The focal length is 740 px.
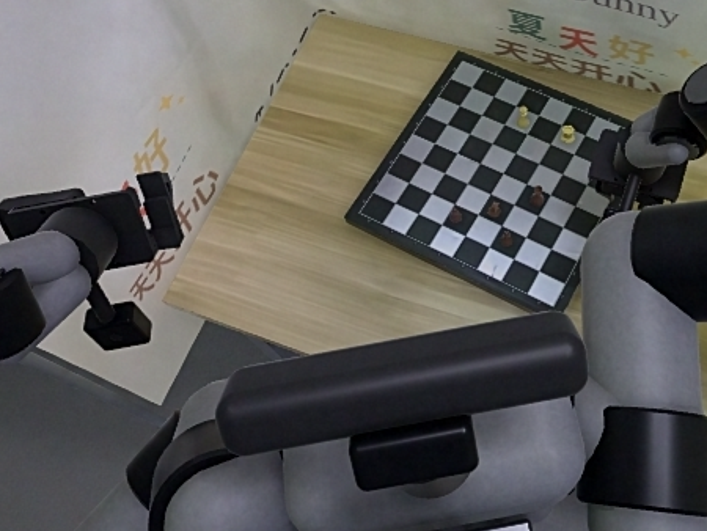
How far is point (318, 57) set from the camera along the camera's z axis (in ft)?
3.837

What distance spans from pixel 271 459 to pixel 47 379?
1.506 m

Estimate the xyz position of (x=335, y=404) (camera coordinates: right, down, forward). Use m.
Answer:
(-0.007, 0.063, 0.353)

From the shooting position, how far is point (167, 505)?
0.522 m

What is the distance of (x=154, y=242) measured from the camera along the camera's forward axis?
646mm

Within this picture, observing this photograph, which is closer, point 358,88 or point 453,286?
point 453,286

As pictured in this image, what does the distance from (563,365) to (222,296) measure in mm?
756

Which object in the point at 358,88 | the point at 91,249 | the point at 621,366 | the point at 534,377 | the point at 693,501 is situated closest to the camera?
the point at 534,377

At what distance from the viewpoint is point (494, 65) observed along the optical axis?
1.084 metres

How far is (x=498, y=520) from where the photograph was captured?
1.889ft

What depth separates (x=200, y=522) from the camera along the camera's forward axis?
0.504 metres

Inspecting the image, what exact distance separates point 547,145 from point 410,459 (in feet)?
2.486

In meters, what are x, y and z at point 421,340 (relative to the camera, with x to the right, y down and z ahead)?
(0.035, 0.036, 0.370)

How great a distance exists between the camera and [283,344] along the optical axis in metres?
1.004

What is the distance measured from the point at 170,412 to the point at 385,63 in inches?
40.14

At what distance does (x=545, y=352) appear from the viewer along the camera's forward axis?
34.1cm

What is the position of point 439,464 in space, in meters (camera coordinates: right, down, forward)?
(0.041, 0.092, 0.353)

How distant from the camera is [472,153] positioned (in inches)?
40.77

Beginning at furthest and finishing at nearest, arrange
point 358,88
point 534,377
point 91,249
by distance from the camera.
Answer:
point 358,88 > point 91,249 > point 534,377

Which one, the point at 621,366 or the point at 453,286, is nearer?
the point at 621,366

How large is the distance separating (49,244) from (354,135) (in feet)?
1.995

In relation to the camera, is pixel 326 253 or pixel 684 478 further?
pixel 326 253

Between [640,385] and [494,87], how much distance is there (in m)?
0.685
